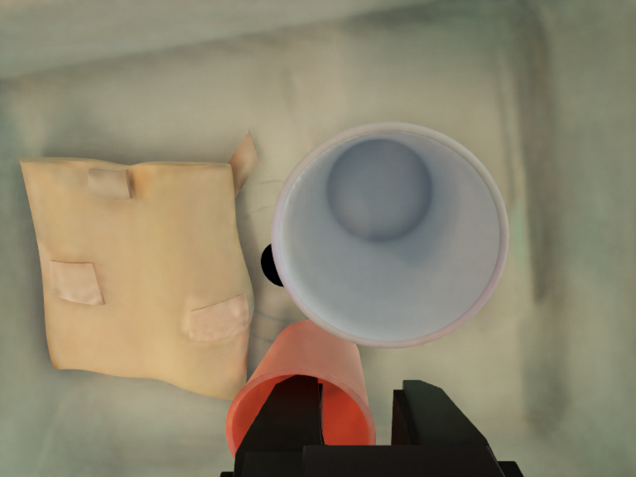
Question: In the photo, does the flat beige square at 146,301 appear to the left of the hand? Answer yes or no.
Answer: yes

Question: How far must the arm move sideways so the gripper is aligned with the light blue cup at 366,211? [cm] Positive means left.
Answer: -0.5

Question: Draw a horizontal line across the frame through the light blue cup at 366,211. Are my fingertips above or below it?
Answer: below

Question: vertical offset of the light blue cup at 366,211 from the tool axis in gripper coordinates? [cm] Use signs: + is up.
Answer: 5.4

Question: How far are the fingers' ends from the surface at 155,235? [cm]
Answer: 8.4

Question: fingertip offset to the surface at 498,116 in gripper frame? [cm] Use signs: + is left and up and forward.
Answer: -4.7, 8.5, 3.5

